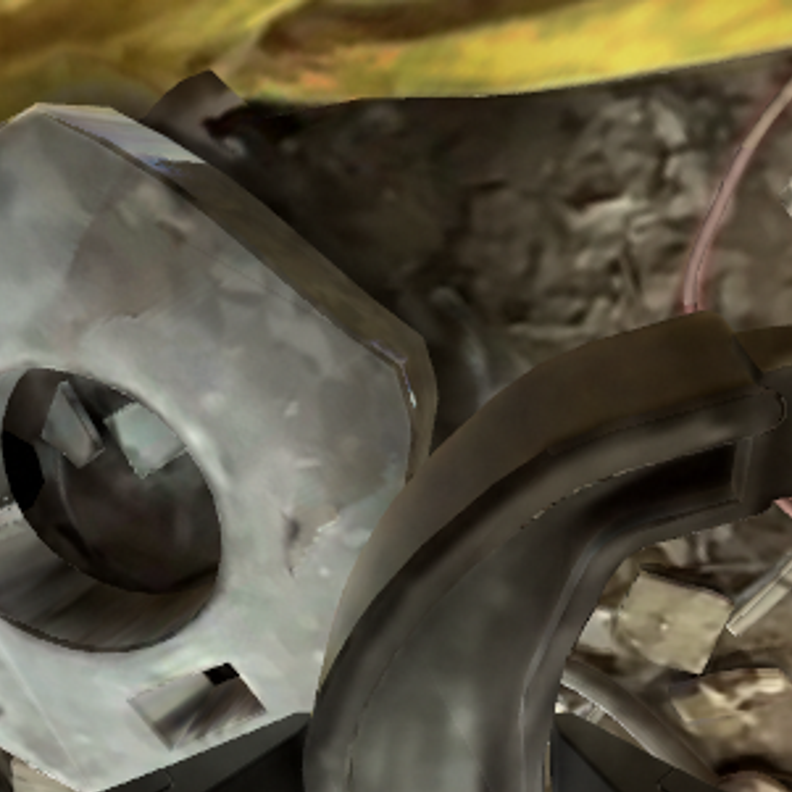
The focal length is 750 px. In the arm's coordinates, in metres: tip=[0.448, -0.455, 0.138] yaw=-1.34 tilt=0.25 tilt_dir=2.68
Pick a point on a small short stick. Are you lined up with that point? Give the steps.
Small short stick: pixel (788, 580)
Spot straight below the gripper: (508, 501)
Gap right in the image ≈ 0.077 m
Gap up in the image ≈ -0.015 m
Image right, in the arm's axes = (cos(yaw), sin(yaw)) = (cos(-1.34), sin(-1.34)) = (0.229, -0.973)
Image up, in the arm's axes = (-sin(yaw), cos(yaw)) = (0.973, 0.229)
Move = gap right * image right + gap up * image up = 0.077 * (0.229, -0.973) + (-0.015) * (0.973, 0.229) = (0.003, -0.078) m
Target = tip + move = (0.448, -0.455) + (0.003, -0.078) = (0.451, -0.533) m
Length of the move = sqrt(0.003^2 + (-0.078)^2) = 0.078 m
Lined up (within 0.02 m)? 0.078 >= 0.02, so no
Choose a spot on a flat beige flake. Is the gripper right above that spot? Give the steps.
Flat beige flake: pixel (651, 622)
Spot straight below the gripper: (508, 501)
Gap right in the image ≈ 0.042 m
Gap up in the image ≈ -0.035 m
Image right, in the arm's axes = (cos(yaw), sin(yaw)) = (cos(-1.34), sin(-1.34)) = (0.229, -0.973)
Image up, in the arm's axes = (-sin(yaw), cos(yaw)) = (0.973, 0.229)
Move = gap right * image right + gap up * image up = 0.042 * (0.229, -0.973) + (-0.035) * (0.973, 0.229) = (-0.024, -0.049) m
Target = tip + move = (0.448, -0.455) + (-0.024, -0.049) = (0.424, -0.504) m
Length of the move = sqrt((-0.024)^2 + (-0.049)^2) = 0.055 m
Lined up (within 0.02 m)? 0.055 >= 0.02, so no
